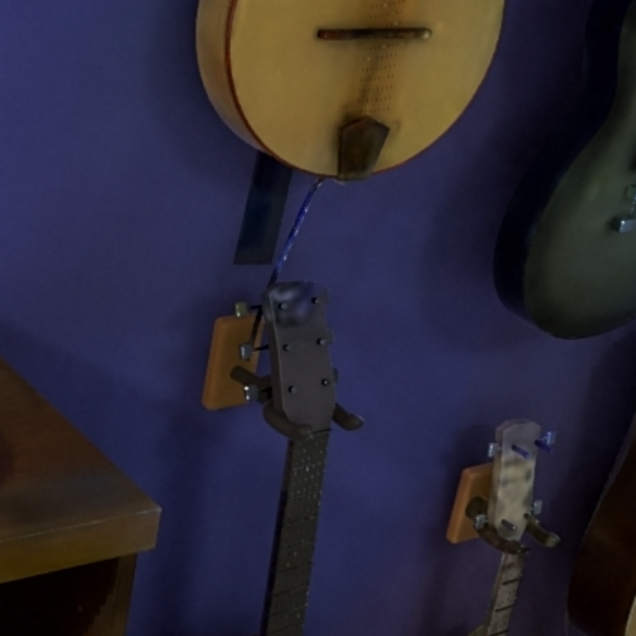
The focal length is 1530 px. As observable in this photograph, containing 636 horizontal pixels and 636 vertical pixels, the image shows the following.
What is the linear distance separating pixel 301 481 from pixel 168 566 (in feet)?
0.833

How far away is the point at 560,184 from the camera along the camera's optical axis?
1.600m

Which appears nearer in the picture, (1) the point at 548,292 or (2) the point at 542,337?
(1) the point at 548,292

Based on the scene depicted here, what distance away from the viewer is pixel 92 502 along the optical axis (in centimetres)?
104.5

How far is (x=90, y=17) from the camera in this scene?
4.433ft

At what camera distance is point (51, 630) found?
1169 mm

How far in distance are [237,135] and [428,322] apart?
1.309ft

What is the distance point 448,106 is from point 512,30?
0.670 feet

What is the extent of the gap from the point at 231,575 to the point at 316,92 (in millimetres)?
623

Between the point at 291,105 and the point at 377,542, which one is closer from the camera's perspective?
the point at 291,105

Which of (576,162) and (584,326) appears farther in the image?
(584,326)

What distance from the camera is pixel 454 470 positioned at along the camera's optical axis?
1.936m

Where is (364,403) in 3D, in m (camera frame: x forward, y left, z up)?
(1.781, -0.054, -0.099)

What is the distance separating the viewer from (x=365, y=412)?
5.869 feet

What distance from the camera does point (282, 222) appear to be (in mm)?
1588

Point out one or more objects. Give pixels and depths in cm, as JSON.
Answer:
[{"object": "mandolin", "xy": [383, 2], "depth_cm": 142.4}]

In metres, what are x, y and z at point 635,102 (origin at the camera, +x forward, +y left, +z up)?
(1.611, -0.332, 0.226)

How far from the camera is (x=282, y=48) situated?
1373 millimetres
